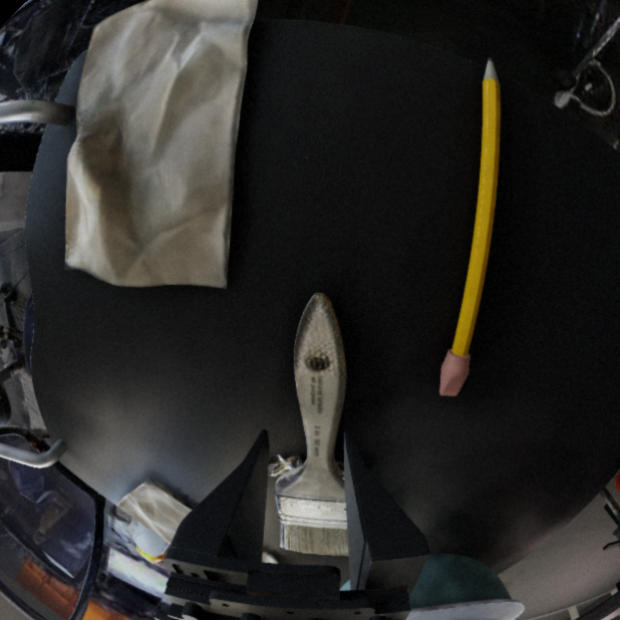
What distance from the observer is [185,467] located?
0.189 metres

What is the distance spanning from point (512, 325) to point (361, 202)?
94mm

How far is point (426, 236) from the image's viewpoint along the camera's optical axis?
0.403 ft

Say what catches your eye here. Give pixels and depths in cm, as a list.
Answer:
- beige cloth [172, 86]: 10.6 cm
- paintbrush [318, 366]: 13.9 cm
- white plate [468, 618]: 11.1 cm
- yellow pencil [459, 352]: 12.6 cm

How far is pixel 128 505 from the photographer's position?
22.5cm

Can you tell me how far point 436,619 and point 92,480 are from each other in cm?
33.4

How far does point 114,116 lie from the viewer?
0.120 meters

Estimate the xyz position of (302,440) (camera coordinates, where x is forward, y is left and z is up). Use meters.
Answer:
(0.165, 0.005, -0.075)

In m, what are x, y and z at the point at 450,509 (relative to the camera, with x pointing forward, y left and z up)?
(0.170, -0.100, -0.142)

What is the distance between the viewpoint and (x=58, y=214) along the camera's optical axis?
0.473 feet

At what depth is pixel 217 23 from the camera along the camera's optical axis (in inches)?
3.83

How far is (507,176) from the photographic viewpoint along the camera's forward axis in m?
0.108

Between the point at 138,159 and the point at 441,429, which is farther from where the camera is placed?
the point at 441,429

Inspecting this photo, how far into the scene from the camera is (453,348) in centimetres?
12.9

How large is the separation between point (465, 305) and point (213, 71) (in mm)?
156

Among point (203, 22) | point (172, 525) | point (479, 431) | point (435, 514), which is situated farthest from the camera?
point (172, 525)

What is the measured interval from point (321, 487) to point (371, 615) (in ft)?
0.342

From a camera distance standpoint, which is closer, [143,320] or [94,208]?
[94,208]
